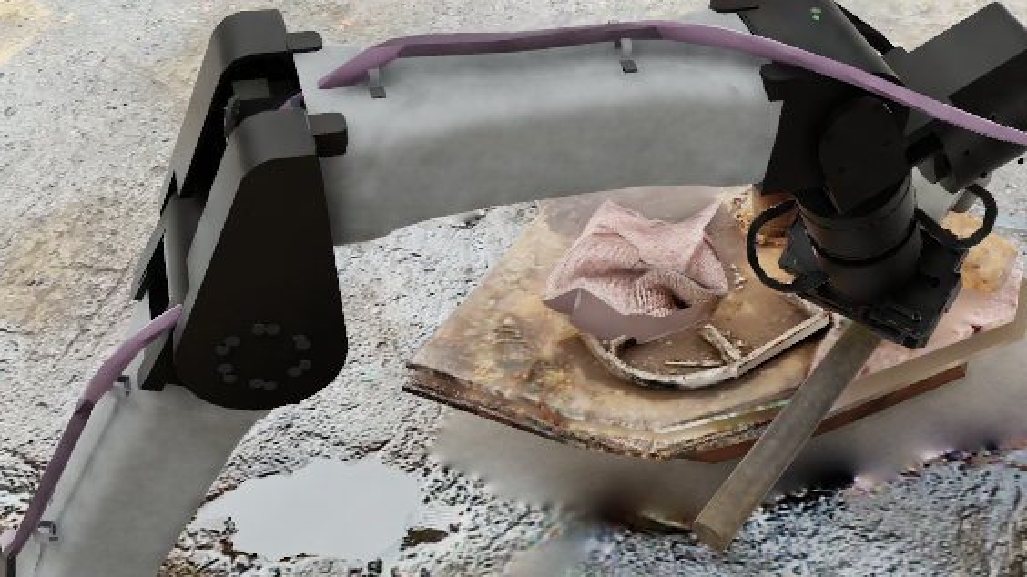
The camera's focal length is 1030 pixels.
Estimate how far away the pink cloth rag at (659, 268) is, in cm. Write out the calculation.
Physical size ~ 11.7 cm
Opposite edges: (550, 275), (721, 265)
Size in pixels = sqrt((721 - 550)**2 + (275 - 265)**2) = 171 px
Distance from the camera = focal length * physical size / size in pixels = 1030 * 11.7 / 171 = 70.5 cm
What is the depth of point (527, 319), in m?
0.697
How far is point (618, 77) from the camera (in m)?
0.392
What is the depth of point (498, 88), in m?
0.379
